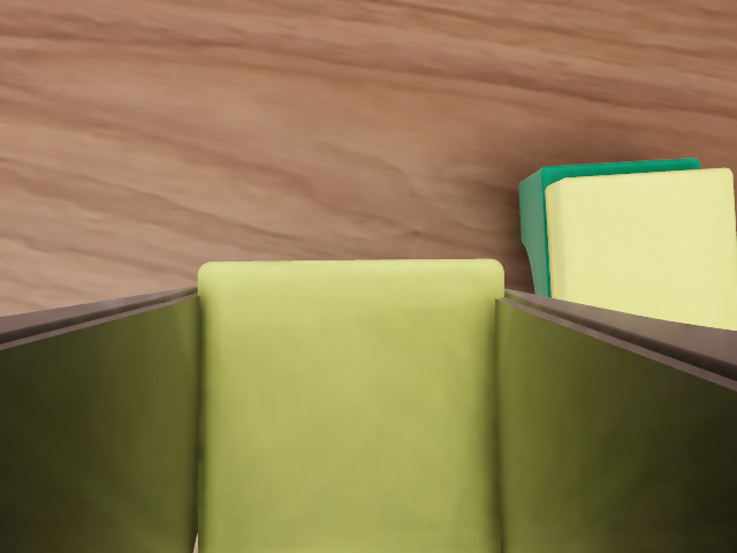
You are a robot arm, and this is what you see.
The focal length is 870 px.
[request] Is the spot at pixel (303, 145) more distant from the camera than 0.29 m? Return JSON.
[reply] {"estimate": false}
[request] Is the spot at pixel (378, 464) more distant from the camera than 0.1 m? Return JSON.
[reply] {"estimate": false}
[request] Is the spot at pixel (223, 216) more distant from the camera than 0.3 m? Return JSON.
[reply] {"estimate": false}
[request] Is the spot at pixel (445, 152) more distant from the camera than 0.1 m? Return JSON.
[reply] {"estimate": true}
